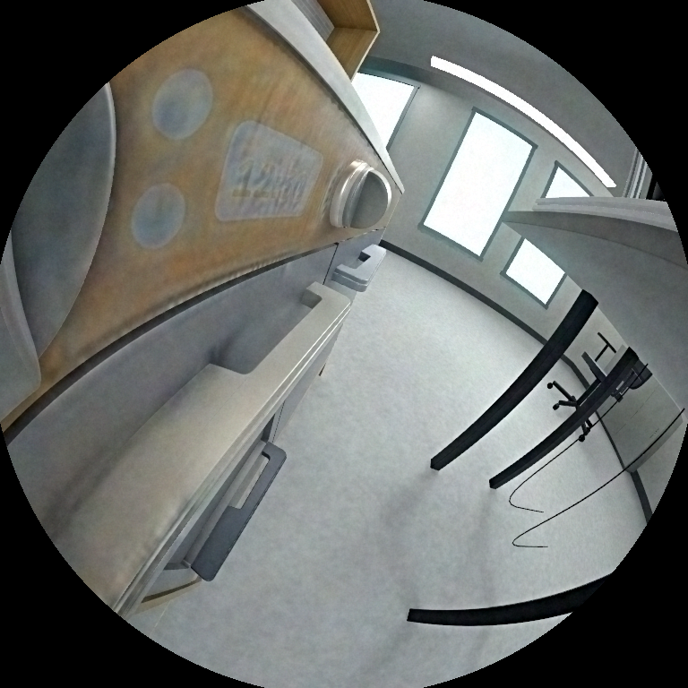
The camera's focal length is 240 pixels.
From the camera's viewpoint, is pixel column 417, row 410 closer in than pixel column 402, row 520? True or false? Answer: false
Compute the depth of the control knob at column 369, row 207 in camera coordinates. Give it in millimeters. Answer: ~152 mm
Compute the depth difference, pixel column 563, row 504 minus pixel column 406, row 569. Give it in millimeters. Answer: ~241 mm
What's the distance to pixel column 485, row 348 from the camera position (millimeters)? Answer: ~1613 mm
Can you see whether pixel column 322, row 323 or pixel column 336, row 532 is farther from the camera? Answer: pixel column 336, row 532
How far from pixel column 406, row 569 is the control knob at column 369, row 207 (millimeters)? Answer: ~669 mm
Give an estimate of the distance between pixel column 322, row 323 and pixel column 563, row 504. Give it in millimeters. Answer: ~1379 mm
